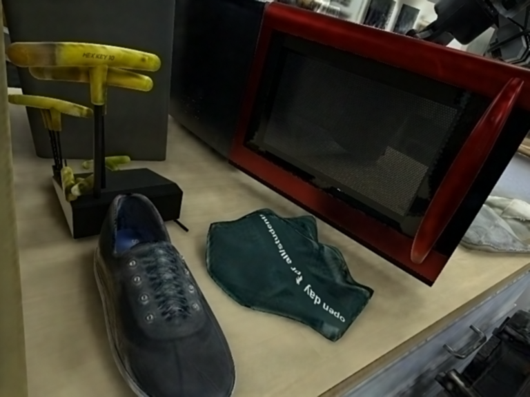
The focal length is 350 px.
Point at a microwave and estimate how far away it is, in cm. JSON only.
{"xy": [404, 147], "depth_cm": 43.9}
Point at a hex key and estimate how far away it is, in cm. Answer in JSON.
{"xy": [73, 108], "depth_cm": 41.8}
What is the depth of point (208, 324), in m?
0.29
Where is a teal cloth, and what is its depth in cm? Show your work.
Position in the image: (267, 265)
Edge pixels: (207, 233), (371, 297)
Size in the image = sqrt((371 - 207)^2 + (297 - 233)^2) = 176 px
Real size: about 20.8 cm
Depth = focal length * real size / size in the image = 350 * 20.8 / 176 = 41.4 cm
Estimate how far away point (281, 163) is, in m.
0.56
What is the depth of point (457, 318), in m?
0.53
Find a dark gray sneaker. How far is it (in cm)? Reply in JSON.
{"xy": [148, 284], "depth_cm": 27.8}
